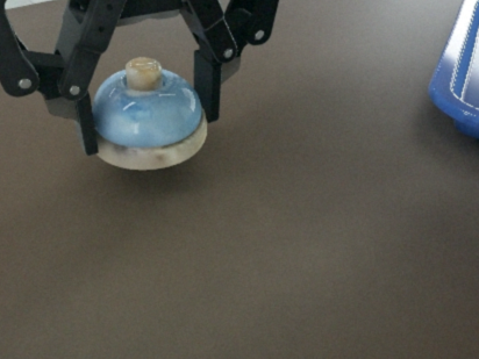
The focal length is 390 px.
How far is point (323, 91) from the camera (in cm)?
29.9
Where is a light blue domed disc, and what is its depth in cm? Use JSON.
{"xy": [134, 124], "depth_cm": 18.9}
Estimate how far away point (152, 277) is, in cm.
17.6
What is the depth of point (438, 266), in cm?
18.2
